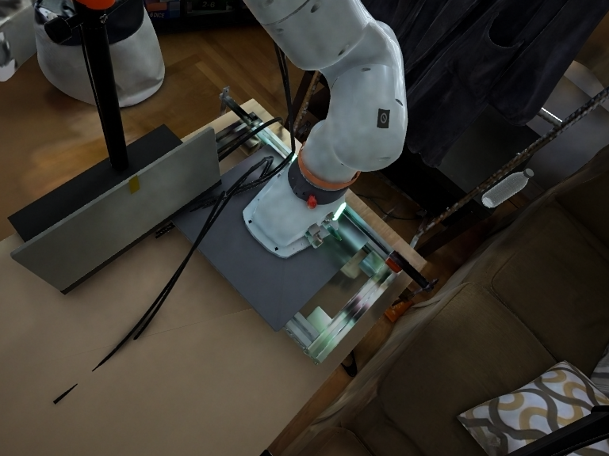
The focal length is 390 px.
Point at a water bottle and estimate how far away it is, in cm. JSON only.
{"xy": [502, 189], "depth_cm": 135.1}
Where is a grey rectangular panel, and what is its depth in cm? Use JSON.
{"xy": [132, 203], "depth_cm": 66.0}
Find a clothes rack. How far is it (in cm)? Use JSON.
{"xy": [505, 169], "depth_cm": 125.4}
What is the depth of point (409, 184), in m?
1.72
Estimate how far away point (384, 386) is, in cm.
108.2
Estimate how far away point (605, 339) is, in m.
1.30
